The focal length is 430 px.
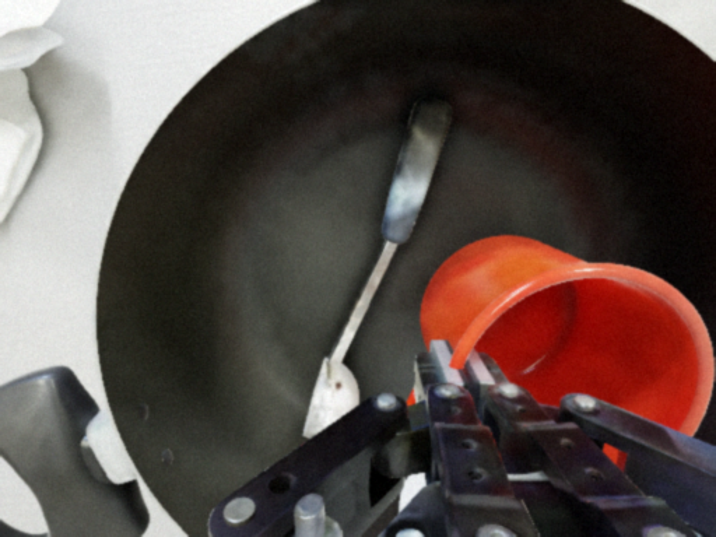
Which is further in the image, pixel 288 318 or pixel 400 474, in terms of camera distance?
pixel 288 318

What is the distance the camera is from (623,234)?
0.732ft

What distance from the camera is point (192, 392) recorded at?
0.208m

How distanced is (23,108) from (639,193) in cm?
31.4

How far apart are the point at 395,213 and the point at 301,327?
8.9 cm

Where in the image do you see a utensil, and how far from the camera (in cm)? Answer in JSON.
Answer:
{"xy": [424, 130], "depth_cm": 21.1}

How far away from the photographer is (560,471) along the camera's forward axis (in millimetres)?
84

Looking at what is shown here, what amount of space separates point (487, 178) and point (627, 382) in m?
0.118

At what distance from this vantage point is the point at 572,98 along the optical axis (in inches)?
7.66

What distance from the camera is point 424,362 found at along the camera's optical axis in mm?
151

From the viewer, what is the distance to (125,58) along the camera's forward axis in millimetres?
222

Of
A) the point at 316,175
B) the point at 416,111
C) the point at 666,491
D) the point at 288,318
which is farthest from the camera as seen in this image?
the point at 288,318

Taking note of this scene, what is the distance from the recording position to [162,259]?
186 mm

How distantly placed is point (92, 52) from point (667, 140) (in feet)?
0.887

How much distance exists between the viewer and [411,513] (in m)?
0.082

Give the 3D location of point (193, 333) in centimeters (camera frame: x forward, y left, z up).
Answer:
(22.1, 8.4, -3.3)

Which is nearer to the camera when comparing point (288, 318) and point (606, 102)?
point (606, 102)

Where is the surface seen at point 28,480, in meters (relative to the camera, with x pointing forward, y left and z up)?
(0.155, 0.119, -0.076)
